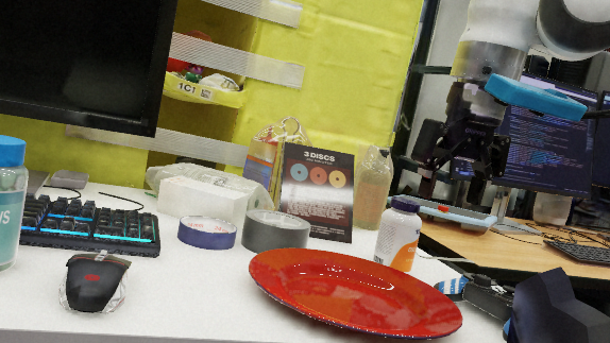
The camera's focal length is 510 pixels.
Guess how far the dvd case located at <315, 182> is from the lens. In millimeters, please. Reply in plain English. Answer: Estimated at 942 mm.
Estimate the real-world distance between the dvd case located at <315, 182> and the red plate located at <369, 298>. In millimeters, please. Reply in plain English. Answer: It comes to 321 mm.
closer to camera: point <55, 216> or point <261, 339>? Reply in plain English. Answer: Point <261, 339>, I think.
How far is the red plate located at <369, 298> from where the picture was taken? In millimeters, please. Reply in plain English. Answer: Its depth is about 661 mm.
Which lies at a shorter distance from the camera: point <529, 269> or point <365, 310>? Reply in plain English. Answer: That would be point <365, 310>.
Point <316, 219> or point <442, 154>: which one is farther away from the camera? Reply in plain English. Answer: Point <316, 219>, it's more distant.
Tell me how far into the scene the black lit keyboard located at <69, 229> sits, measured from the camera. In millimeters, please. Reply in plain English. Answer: The black lit keyboard located at <69, 229> sits about 615 mm away.
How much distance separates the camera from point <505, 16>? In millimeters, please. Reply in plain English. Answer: 649 mm or so.
